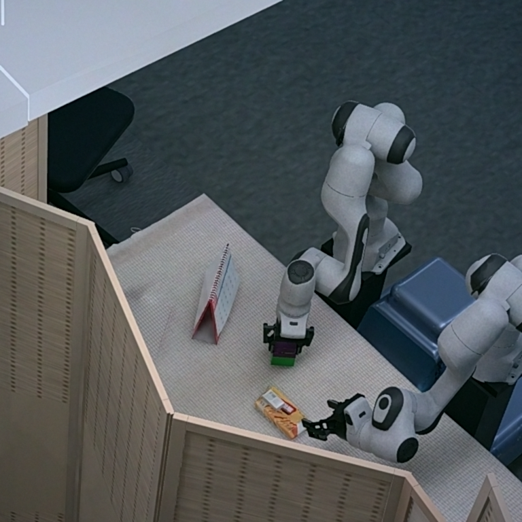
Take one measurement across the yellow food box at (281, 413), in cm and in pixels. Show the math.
Real size: about 7.7 cm
Endpoints: (273, 423), (292, 403)
Size in pixels = sqrt((292 - 273)^2 + (423 - 403)^2) = 28 px
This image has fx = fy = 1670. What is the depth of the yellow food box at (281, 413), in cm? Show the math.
Distance = focal length * real size / size in pixels = 1670 * 7.7 / 28 = 459.2 cm
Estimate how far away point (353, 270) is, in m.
4.256
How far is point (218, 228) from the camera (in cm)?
481.0
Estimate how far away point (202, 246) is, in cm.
476.1
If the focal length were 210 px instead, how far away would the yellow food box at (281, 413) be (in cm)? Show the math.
Distance = focal length * real size / size in pixels = 210 * 7.7 / 28 = 57.8 cm
